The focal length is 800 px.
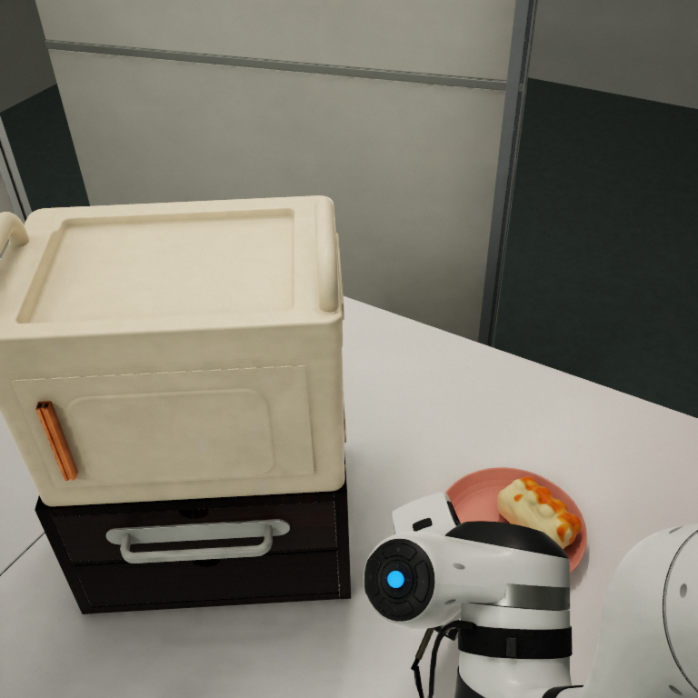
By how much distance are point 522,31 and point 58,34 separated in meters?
0.940

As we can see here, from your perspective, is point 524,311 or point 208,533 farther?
point 524,311

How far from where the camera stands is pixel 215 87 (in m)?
1.625

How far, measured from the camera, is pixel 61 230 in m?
0.873

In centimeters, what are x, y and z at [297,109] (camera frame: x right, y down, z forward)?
(-10.3, -48.1, 160.7)

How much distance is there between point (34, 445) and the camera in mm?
806

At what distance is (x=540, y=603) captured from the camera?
2.228 ft

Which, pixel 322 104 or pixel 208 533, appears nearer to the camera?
pixel 208 533

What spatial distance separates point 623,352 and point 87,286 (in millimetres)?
1998

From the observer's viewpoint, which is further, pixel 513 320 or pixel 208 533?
pixel 513 320

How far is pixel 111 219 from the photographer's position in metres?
0.888

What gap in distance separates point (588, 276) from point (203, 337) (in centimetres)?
226.9

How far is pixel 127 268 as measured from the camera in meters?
0.831

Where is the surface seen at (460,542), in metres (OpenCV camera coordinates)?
(0.100, 0.173, 0.716)

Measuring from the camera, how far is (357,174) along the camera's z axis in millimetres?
1667

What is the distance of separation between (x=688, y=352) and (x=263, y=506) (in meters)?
1.949

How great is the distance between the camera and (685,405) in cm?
229.0

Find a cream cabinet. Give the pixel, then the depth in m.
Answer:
(187, 297), 0.791 m
